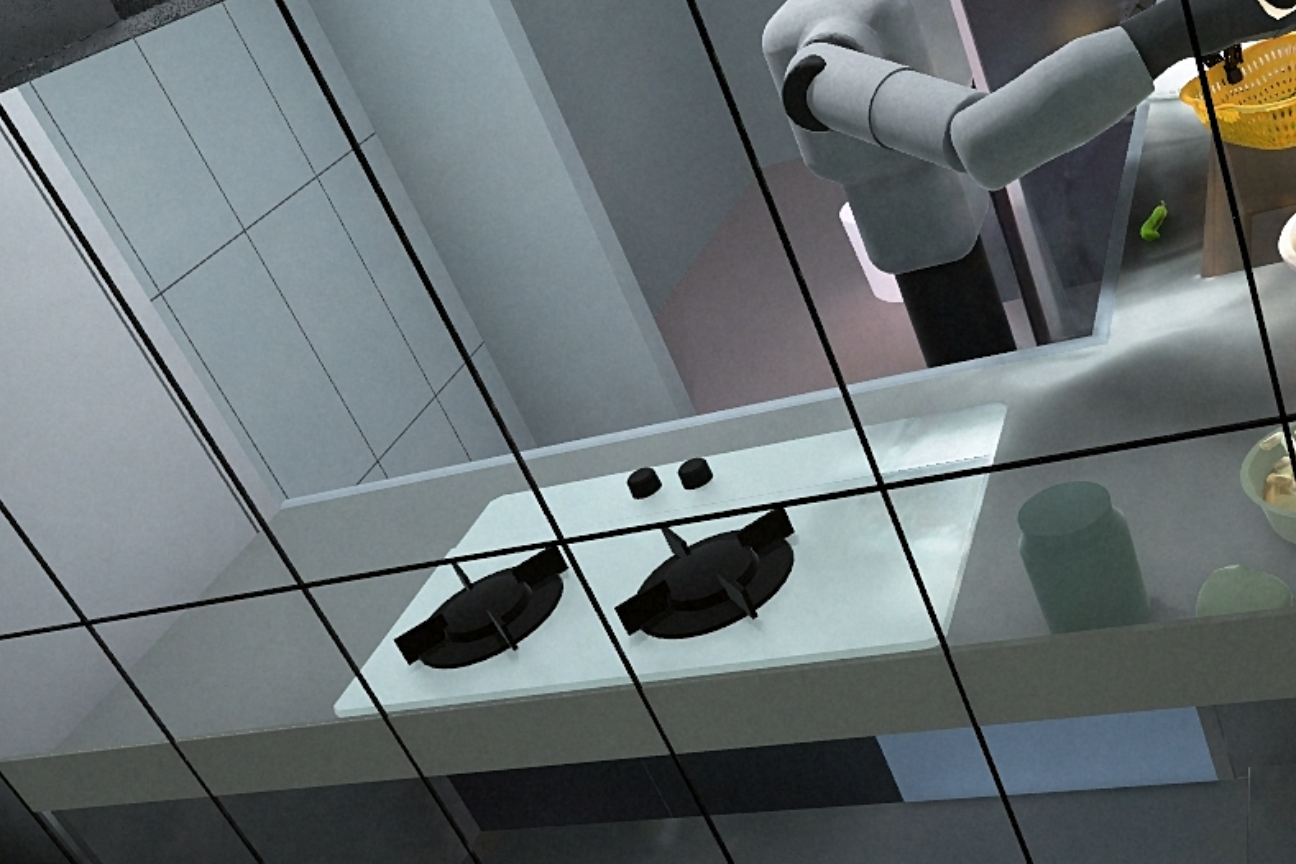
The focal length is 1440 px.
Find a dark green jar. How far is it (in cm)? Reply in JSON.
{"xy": [1096, 541], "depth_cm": 116.6}
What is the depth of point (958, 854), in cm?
201.9
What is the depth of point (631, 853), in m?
2.286
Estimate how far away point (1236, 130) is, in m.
1.929
